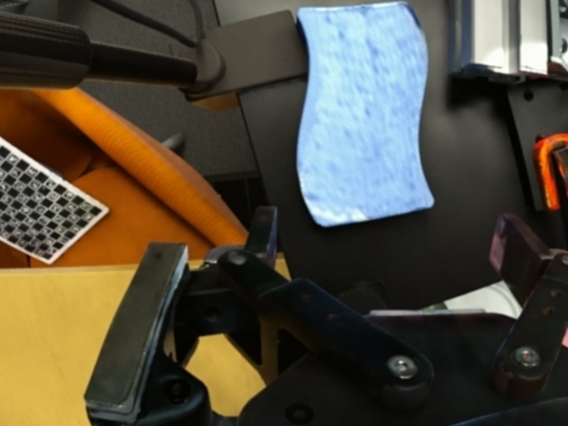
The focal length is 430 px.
<question>camera to the checkered board at (x=2, y=192) distance pls
I need it in millimetres. Tell me briefly.</question>
<answer>Looks like 617 mm.</answer>
<question>Tell me how far into the scene point (x=456, y=95) sits, measured from the camera. I need it in millimetres. Answer in a sentence.</question>
<answer>I'd estimate 215 mm.</answer>
<question>Tell me the distance from the viewpoint to point (x=278, y=315). I need it in millimetres. Answer in a sentence.</question>
<answer>I'd estimate 93 mm.</answer>
<question>Is point (x=60, y=211) less than 1000 mm from the camera? Answer yes or no.</question>
<answer>yes</answer>
<question>How far is point (x=468, y=226) from me, looking through this camera? I need it in millimetres. Answer in a sentence.</question>
<answer>It's about 226 mm away.</answer>
<question>Quick sanity check: point (x=356, y=408) more than 130 mm out from the camera? Answer yes or no.</question>
<answer>no</answer>
<question>Now determine: point (x=234, y=352) or point (x=320, y=293), which is farther from the camera? Answer in a sentence.</question>
<answer>I'd go with point (x=234, y=352).</answer>
